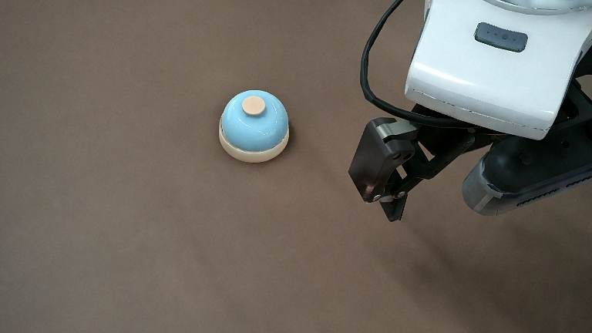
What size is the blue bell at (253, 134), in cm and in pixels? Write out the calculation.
Real size ≈ 6.5 cm
Opposite edges: (253, 90), (253, 162)
Apparent size = 162 - 90 = 72 px
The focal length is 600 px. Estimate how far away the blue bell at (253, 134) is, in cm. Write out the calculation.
Depth = focal length * real size / apparent size = 600 * 6.5 / 72 = 54.2 cm
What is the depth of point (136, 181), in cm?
53.3
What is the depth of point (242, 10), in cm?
65.1
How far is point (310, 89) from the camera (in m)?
0.598
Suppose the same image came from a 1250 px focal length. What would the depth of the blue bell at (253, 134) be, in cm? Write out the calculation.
Depth = focal length * real size / apparent size = 1250 * 6.5 / 72 = 112.8 cm
